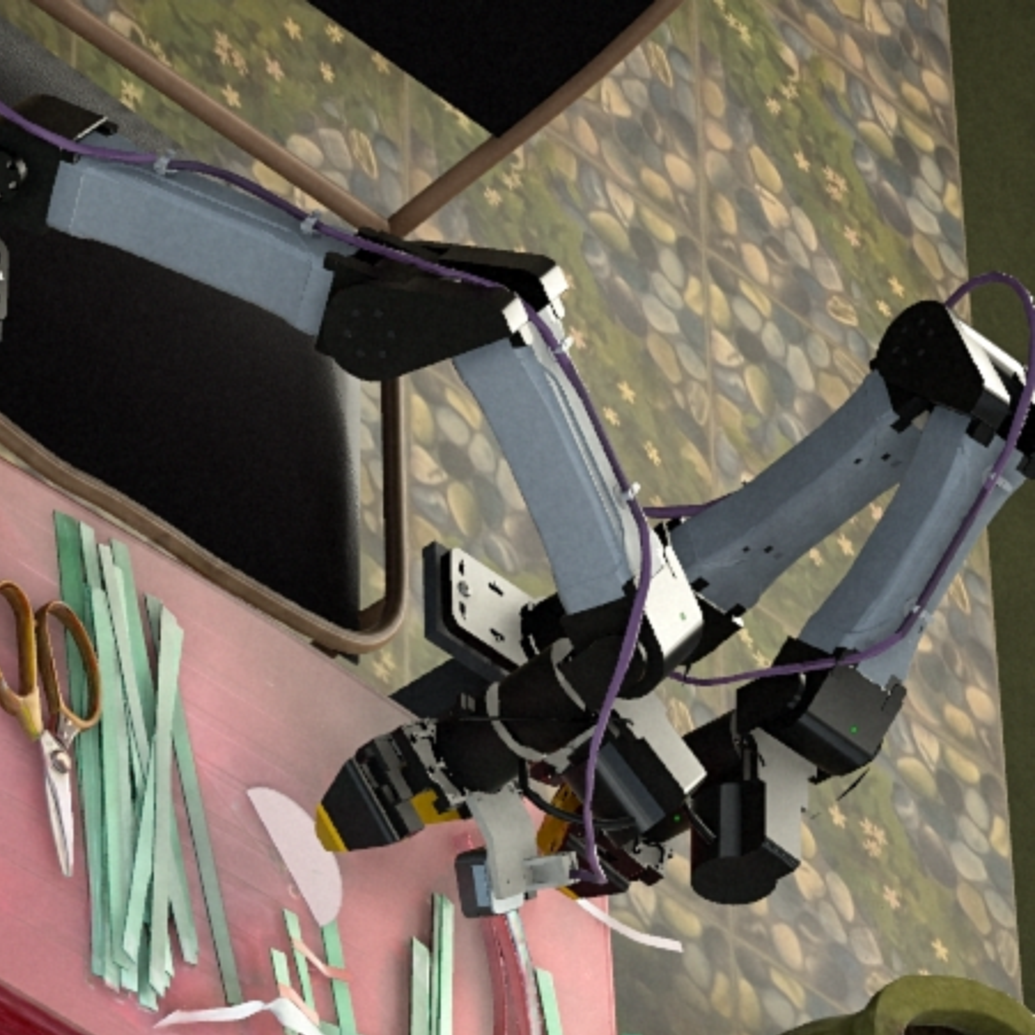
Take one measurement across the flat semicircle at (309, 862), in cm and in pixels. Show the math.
Actual size: about 9.1 cm
Edges: (270, 789), (337, 913)
Size in the image = sqrt((337 - 270)^2 + (913 - 789)^2) = 141 px
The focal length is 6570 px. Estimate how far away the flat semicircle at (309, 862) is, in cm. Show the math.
Depth = focal length * actual size / size in the image = 6570 * 9.1 / 141 = 424.0 cm
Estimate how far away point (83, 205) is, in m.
4.10
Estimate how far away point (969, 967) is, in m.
5.82
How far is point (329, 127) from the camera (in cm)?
567.5
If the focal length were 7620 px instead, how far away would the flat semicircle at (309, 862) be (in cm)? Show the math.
Depth = focal length * actual size / size in the image = 7620 * 9.1 / 141 = 491.8 cm
